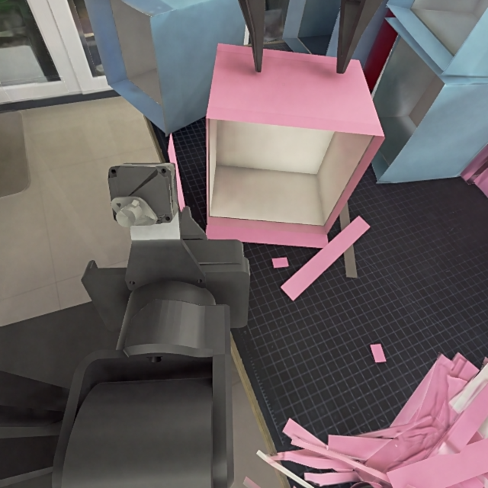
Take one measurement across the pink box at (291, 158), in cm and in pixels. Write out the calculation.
Real size ≈ 19.8 cm
Opposite edges: (283, 230), (304, 53)
Size in pixels = sqrt((304 - 283)^2 + (230 - 53)^2) = 178 px
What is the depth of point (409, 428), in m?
0.282
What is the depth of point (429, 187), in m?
0.458
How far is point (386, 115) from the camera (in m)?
0.532
